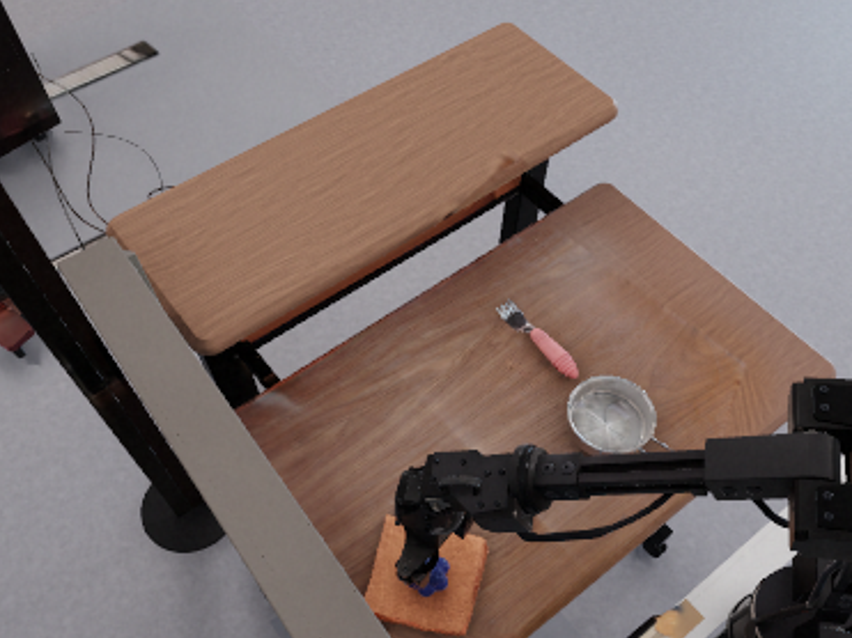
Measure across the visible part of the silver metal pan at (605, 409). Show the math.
Actual size ≈ 9.7 cm
Edges: (567, 418), (654, 412)
Size in the image = √((654 - 567)² + (418 - 412)²) = 87 px
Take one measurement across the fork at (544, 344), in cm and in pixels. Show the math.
Actual size ≈ 13.5 cm
Edges: (501, 305), (578, 376)
Size in the image = √((578 - 501)² + (376 - 305)²) = 105 px
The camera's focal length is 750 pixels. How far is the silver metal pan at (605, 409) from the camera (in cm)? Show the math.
Depth = focal length · actual size / size in the image = 750 · 9.7 / 87 = 83.6 cm
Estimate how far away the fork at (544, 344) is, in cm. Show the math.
Depth = focal length · actual size / size in the image = 750 · 13.5 / 105 = 96.4 cm
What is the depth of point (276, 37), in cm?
219.1
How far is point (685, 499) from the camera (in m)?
0.826
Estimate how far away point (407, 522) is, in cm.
60.5
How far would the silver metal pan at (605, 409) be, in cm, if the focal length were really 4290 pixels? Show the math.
Depth = focal length · actual size / size in the image = 4290 · 9.7 / 87 = 478.3 cm
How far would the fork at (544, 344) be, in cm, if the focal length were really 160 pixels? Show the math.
Depth = focal length · actual size / size in the image = 160 · 13.5 / 105 = 20.6 cm
